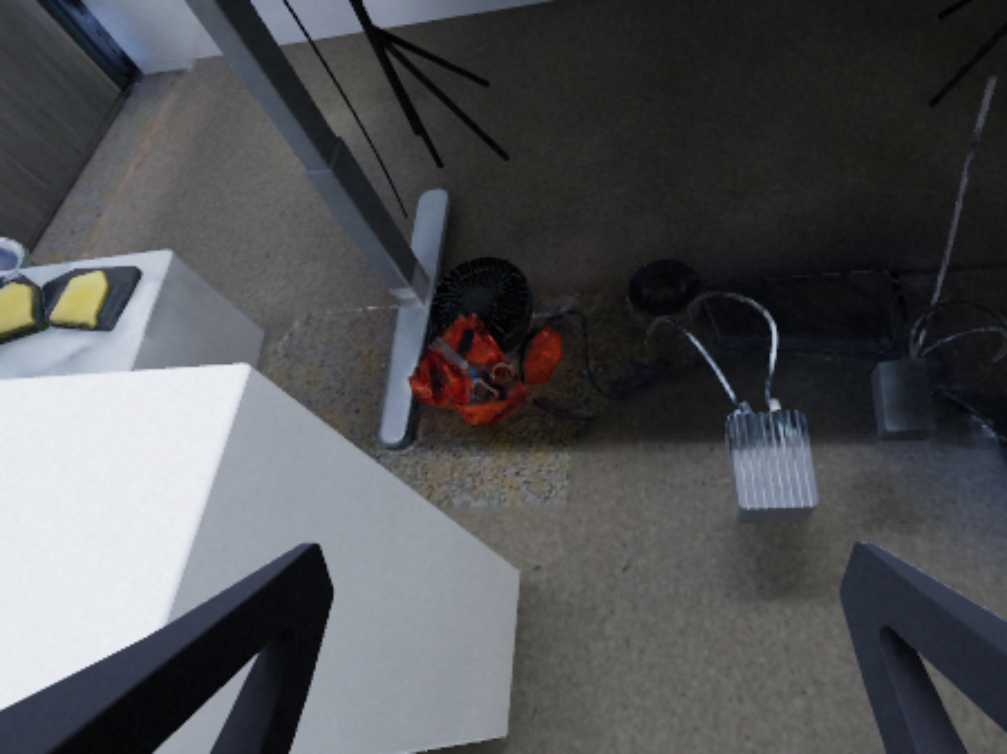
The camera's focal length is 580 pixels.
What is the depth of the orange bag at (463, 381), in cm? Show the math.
Actual size ≈ 19.0 cm
Opposite edges: (434, 338), (491, 422)
Apparent size = √((491 − 434)² + (422 − 338)²) = 102 px
Distance from the camera = focal length × actual size ÷ apparent size = 580 × 19.0 ÷ 102 = 108.0 cm
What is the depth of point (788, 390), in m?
1.028
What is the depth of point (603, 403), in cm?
108.2
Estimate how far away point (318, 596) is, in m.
0.107
